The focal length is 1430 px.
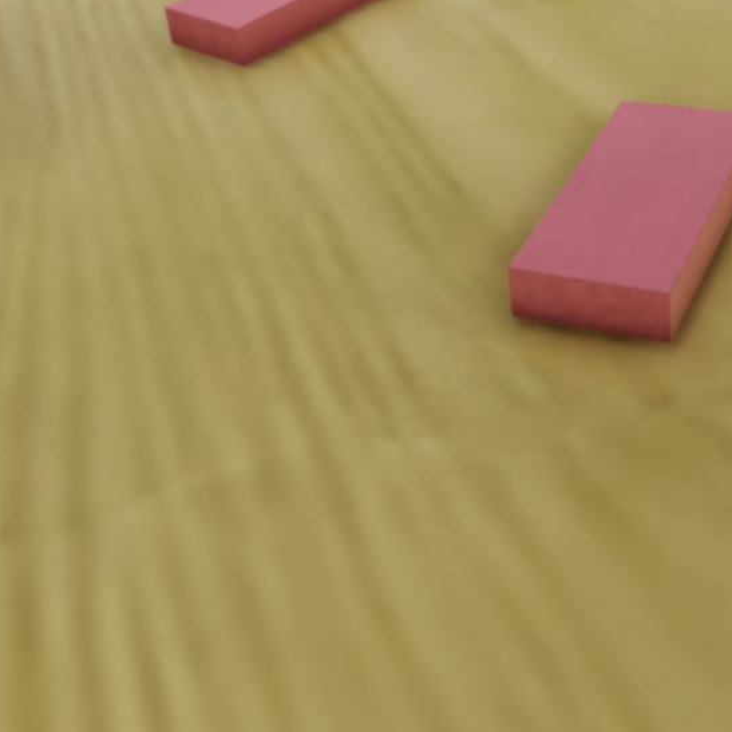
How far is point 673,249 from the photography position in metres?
0.171

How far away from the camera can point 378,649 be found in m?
0.137

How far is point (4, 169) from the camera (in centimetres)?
22.6

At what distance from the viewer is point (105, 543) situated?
0.153m

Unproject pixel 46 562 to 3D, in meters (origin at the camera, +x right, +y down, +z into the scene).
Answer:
(-0.034, 0.021, 0.152)

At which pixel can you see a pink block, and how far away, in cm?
[629,188], 18.3 cm

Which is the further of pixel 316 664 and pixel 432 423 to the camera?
pixel 432 423

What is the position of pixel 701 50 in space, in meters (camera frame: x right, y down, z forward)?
(0.055, -0.051, 0.229)

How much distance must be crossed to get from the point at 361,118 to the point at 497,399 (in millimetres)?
76

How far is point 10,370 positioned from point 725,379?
88mm

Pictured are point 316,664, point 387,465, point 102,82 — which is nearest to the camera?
point 316,664

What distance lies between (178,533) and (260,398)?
0.023 meters

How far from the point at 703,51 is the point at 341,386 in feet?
0.323

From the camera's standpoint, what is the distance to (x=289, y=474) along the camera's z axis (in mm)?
158

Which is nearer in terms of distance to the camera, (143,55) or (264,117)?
(264,117)

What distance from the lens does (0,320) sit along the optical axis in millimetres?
190

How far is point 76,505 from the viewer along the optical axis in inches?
6.25

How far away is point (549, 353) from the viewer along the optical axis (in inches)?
6.68
